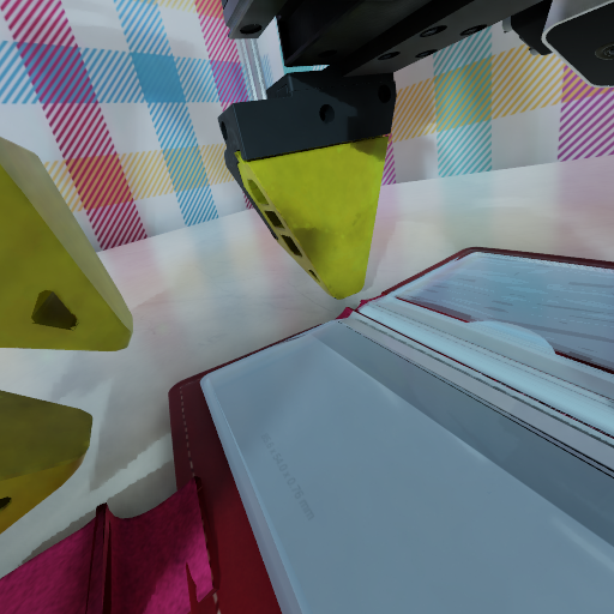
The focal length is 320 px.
If I'm looking through this camera, how far away is the point at [104, 479]? In centimeters, please. Answer: 8.0 centimetres
How far from the camera would you say the point at [326, 100] is? In centimeters, please. Answer: 10.0 centimetres
distance from camera to the point at [217, 283]? In centimeters, please. Answer: 21.4 centimetres
Assess if the point at [132, 139] is at a larger distance from the camera than the point at [264, 127]. Answer: yes
